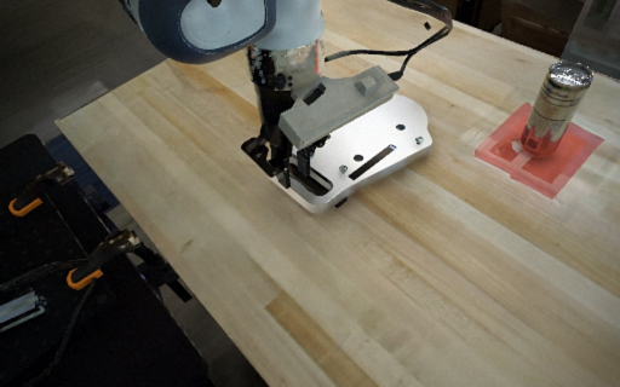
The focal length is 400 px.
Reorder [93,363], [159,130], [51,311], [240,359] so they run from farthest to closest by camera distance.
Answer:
[240,359]
[159,130]
[51,311]
[93,363]

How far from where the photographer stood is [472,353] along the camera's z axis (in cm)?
45.6

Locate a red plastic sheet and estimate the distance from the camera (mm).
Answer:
(598, 140), 616 mm

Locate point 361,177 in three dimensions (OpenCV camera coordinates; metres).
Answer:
(0.074, -0.024, 0.581)

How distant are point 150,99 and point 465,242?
648 mm

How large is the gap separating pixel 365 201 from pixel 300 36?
287 millimetres

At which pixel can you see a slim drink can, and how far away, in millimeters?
(545, 139), 575 millimeters

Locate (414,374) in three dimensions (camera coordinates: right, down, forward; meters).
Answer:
(0.117, 0.202, 0.450)

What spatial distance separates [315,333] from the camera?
1.609 feet

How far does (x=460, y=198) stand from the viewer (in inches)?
22.99

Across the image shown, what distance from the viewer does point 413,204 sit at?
587 millimetres

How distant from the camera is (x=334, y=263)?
545mm

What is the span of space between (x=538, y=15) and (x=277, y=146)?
4.707 feet

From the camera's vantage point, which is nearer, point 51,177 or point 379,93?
point 379,93

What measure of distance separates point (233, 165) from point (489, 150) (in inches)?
16.28

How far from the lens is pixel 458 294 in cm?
49.9

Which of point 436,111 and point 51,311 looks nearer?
point 51,311

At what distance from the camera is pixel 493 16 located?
5.914ft

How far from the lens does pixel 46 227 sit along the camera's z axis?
0.59m
